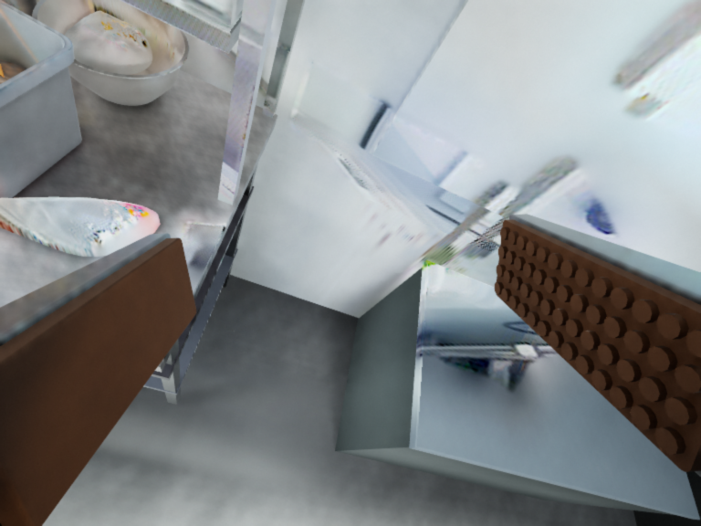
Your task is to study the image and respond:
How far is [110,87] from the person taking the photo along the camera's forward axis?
0.589 m

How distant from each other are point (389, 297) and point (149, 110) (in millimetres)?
1015

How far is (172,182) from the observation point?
634 mm

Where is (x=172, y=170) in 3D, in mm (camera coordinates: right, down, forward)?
(-324, -169, 645)

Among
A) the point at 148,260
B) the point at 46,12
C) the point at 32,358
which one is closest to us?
the point at 32,358

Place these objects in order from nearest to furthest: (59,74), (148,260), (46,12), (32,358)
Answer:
(32,358)
(148,260)
(59,74)
(46,12)

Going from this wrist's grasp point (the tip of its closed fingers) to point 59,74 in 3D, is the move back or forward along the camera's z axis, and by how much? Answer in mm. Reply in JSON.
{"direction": "forward", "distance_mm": 380}

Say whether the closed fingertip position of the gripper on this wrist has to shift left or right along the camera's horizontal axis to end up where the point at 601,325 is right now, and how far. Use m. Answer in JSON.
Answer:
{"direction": "right", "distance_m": 0.042}

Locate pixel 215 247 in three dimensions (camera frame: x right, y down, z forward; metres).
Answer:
(-0.233, -0.026, 0.610)

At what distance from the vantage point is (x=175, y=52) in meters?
0.686

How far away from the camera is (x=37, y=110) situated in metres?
0.478

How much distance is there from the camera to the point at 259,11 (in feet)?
1.235

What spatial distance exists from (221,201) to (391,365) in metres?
0.803

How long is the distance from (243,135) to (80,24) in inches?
15.62

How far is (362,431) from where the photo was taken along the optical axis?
1219mm

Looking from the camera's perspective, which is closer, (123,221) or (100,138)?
(123,221)

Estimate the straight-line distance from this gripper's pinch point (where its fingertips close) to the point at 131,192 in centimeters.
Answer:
62.8

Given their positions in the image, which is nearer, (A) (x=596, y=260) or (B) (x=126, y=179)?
(A) (x=596, y=260)

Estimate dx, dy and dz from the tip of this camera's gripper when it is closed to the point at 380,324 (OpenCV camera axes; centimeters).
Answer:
(12.1, 25.0, 131.0)

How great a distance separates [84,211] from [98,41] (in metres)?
0.314

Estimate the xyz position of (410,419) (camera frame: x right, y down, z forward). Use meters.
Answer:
(0.164, 0.431, 0.971)

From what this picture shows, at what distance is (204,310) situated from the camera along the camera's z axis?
1171 mm

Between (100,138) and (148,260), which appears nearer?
(148,260)

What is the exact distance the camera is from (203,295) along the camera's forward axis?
0.820 m

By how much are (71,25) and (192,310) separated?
2.726 ft

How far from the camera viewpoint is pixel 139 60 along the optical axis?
0.628m

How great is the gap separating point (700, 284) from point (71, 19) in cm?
90.1
